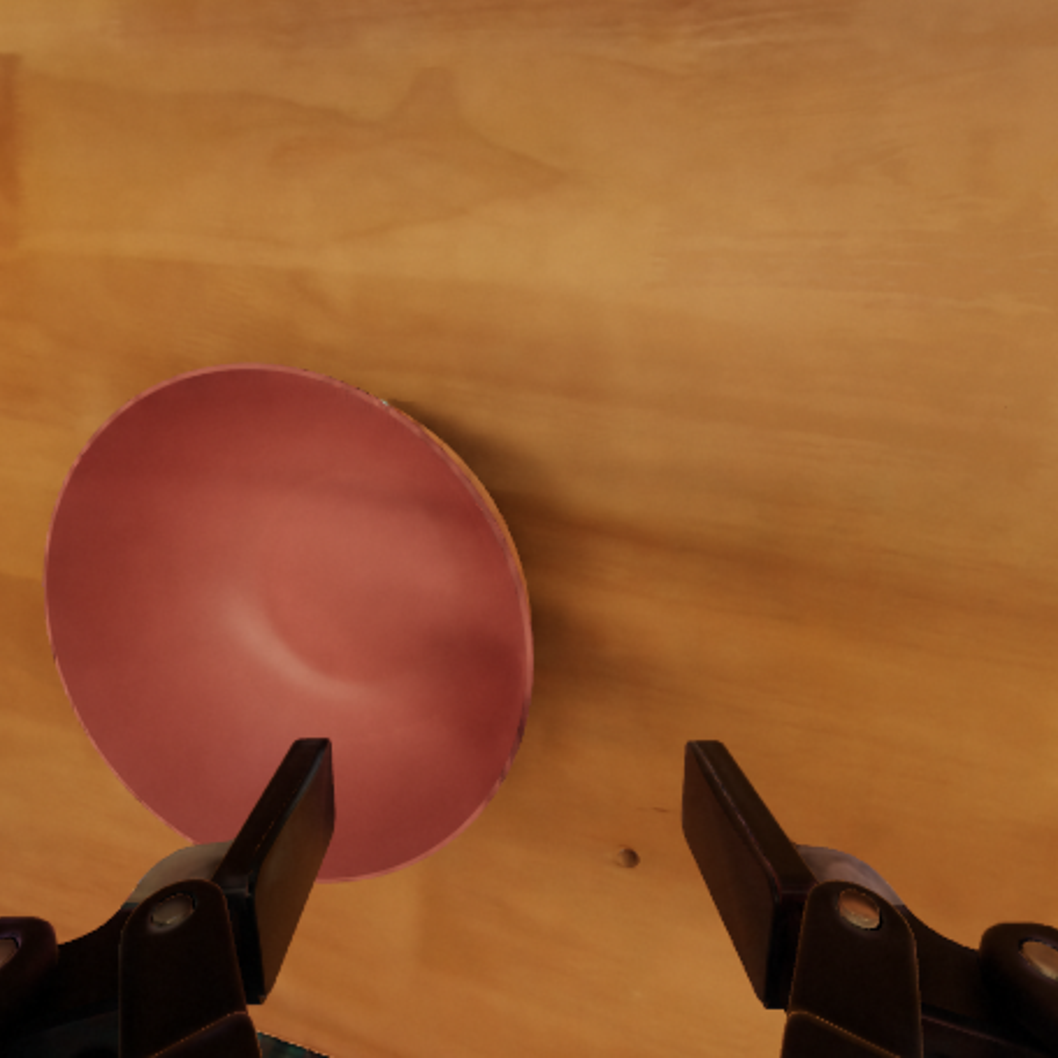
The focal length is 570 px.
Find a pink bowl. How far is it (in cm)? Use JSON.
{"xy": [346, 576], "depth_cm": 23.9}
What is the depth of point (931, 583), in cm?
19.4
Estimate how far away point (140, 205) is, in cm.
23.5
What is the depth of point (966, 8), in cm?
16.8
